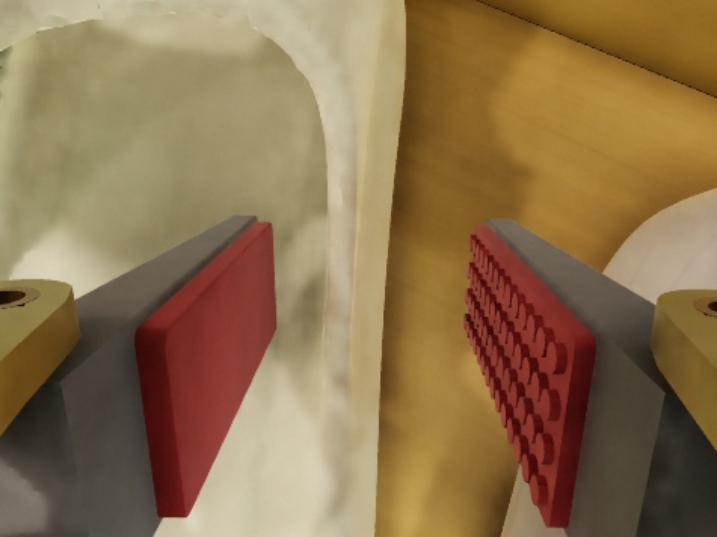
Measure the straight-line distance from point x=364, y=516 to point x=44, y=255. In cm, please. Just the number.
9
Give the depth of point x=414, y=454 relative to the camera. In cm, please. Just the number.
13
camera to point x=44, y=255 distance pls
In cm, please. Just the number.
13
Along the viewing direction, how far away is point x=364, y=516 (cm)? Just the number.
11
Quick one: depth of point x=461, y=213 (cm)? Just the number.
16
